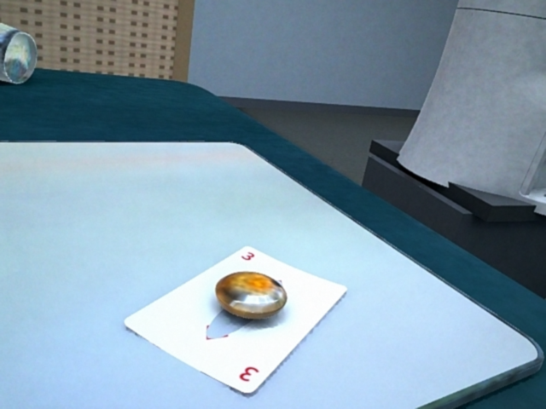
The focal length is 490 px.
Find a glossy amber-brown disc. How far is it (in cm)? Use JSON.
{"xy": [256, 288], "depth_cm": 19.7}
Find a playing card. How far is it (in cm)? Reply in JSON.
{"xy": [169, 319], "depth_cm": 18.7}
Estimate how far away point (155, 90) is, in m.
0.623
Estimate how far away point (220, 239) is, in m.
0.258
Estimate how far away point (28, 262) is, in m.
0.209
